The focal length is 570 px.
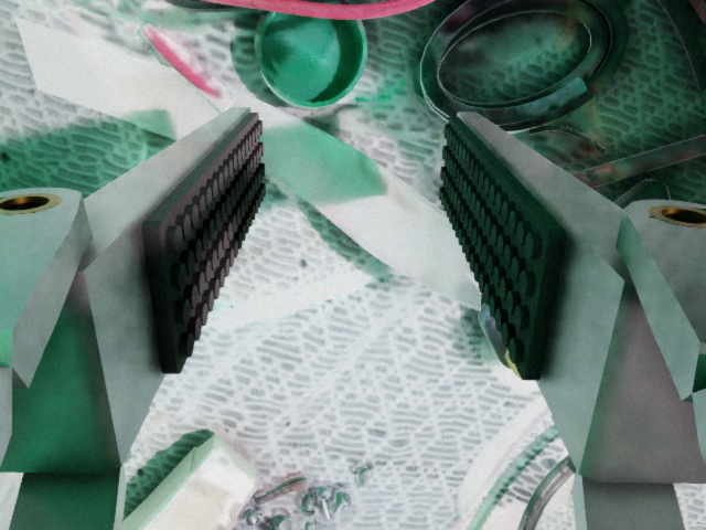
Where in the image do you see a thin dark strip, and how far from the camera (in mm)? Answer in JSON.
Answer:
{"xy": [670, 157], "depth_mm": 175}

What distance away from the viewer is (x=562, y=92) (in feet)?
0.532

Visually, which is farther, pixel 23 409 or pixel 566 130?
pixel 566 130

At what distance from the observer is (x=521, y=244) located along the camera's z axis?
7.0cm

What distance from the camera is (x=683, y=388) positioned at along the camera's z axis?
3.3 cm

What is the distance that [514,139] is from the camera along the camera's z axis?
102mm

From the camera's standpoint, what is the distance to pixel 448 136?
0.403 ft

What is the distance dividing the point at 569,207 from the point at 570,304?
0.043 feet

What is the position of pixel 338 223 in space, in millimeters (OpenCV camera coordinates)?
(-4, -12, 164)

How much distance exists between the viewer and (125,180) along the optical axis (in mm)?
74

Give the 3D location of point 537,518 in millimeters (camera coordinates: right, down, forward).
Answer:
(61, 83, 189)

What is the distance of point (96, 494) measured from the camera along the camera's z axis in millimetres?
56

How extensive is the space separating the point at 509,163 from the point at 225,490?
13.8 centimetres

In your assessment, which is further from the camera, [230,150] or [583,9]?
[583,9]

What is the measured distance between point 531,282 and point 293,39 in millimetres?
121

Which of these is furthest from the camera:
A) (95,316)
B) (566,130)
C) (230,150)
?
(566,130)

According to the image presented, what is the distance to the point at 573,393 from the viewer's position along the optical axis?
0.060 m

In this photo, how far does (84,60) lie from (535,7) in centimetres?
12.6
